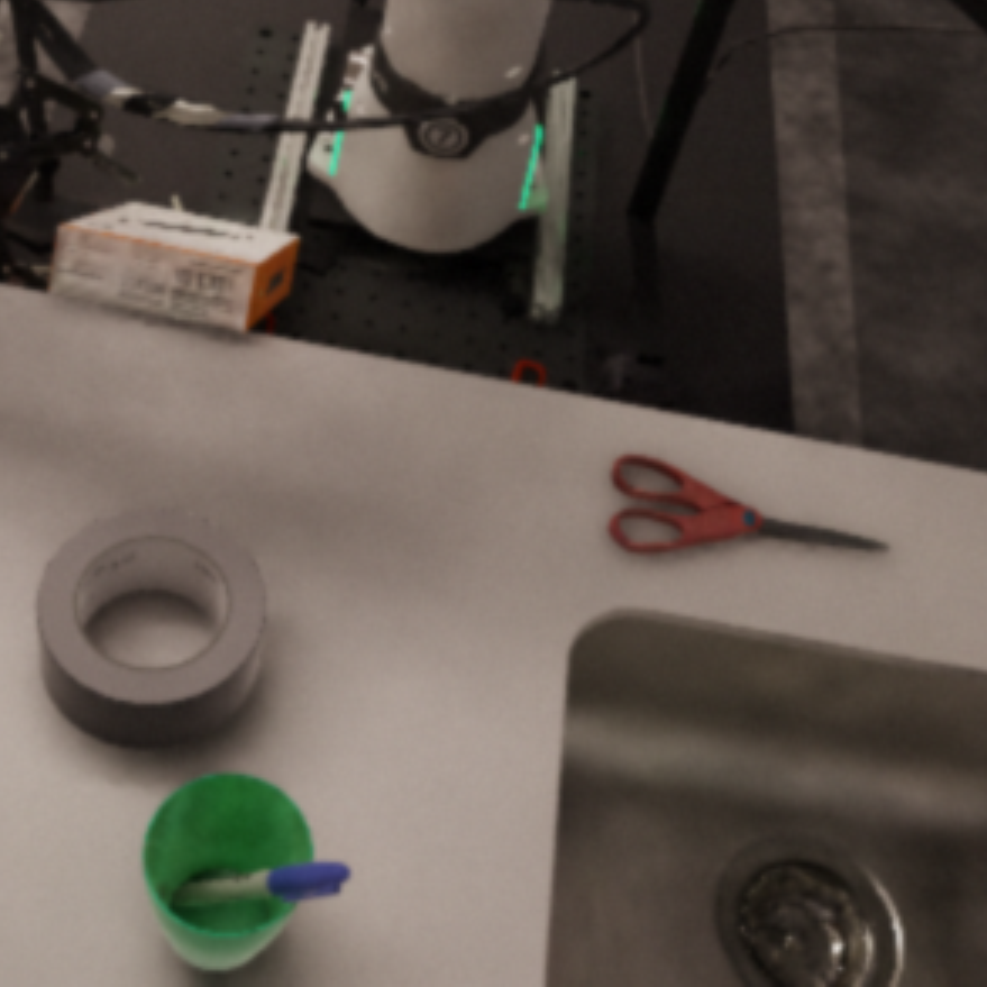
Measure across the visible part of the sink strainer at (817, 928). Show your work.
Actual size ≈ 7.6 cm
Edge pixels: (741, 928), (864, 928)
Size in the image = 864 − 741 = 123 px
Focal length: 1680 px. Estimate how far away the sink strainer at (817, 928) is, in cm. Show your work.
Depth = focal length × actual size ÷ size in the image = 1680 × 7.6 ÷ 123 = 103.8 cm
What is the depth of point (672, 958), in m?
1.00
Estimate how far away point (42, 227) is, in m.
1.24
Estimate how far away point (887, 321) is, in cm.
239.4
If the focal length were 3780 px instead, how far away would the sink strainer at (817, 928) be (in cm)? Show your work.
Depth = focal length × actual size ÷ size in the image = 3780 × 7.6 ÷ 123 = 233.6 cm
